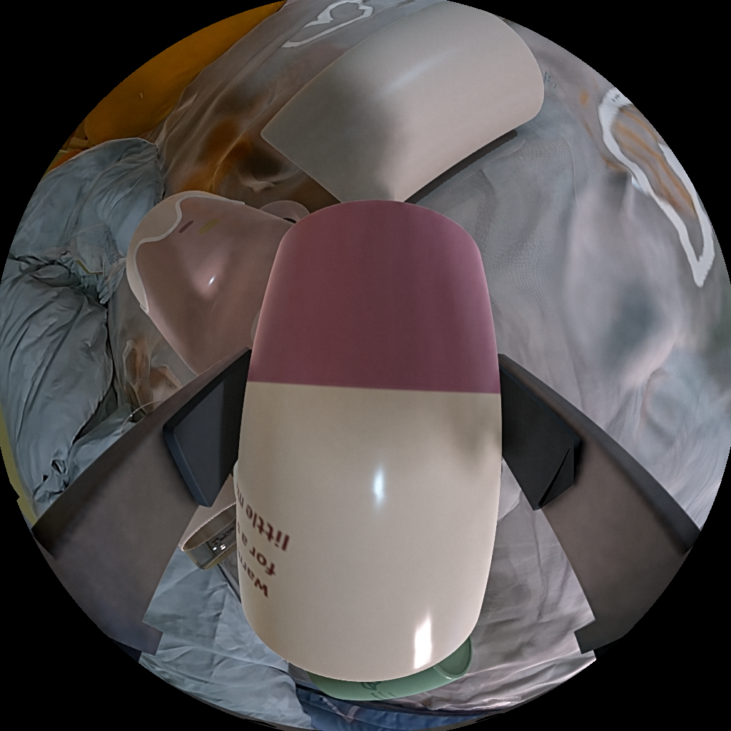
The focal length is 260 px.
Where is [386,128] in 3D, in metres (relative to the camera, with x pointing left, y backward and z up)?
(-0.007, -0.060, 0.079)

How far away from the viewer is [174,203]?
8.5 centimetres

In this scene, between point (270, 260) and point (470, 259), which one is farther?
point (270, 260)

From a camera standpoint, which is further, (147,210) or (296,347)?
(147,210)

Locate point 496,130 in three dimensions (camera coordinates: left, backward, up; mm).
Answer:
(-57, -68, 102)

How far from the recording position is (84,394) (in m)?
0.196

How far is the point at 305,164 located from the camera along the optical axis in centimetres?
6.8

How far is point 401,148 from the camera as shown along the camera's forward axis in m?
0.067

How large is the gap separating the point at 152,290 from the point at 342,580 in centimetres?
11.8

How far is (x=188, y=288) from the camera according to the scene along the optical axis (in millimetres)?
70

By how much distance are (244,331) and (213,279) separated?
0.027 meters

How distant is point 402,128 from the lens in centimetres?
6.1

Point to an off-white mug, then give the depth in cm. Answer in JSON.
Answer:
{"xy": [422, 88], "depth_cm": 4.9}

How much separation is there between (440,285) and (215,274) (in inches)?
2.73

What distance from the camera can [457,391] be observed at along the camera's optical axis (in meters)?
0.040

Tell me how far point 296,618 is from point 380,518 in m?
0.031

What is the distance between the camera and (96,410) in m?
0.210

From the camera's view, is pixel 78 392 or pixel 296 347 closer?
pixel 296 347
